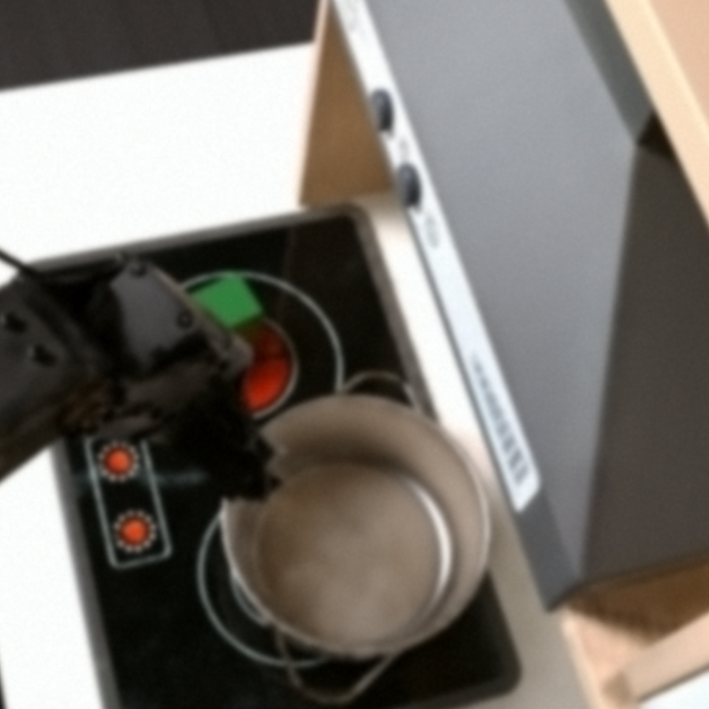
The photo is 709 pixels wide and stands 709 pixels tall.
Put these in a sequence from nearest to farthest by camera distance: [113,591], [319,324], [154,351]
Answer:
[154,351]
[113,591]
[319,324]

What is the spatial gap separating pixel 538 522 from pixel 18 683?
1.060ft

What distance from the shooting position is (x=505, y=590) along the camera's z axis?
57.4 centimetres

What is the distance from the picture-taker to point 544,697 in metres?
0.554

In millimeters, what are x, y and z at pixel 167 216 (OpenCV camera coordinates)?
(-103, -76, 643)

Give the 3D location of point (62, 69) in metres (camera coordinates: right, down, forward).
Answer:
(-0.338, -0.328, 1.361)

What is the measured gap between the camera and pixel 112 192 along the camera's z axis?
64.6 cm

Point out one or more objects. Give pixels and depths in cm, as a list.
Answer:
- silver pot [392,568]: 56.6 cm

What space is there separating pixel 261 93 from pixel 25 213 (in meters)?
0.154

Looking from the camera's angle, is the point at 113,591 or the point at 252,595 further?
the point at 113,591

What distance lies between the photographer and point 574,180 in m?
0.300

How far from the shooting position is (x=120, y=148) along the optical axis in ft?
2.161

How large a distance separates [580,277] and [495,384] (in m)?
0.035

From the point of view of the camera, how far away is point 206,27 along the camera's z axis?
1413 mm

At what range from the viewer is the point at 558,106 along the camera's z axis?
30.6cm

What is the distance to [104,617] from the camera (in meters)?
0.540

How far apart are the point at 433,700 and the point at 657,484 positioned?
0.290m
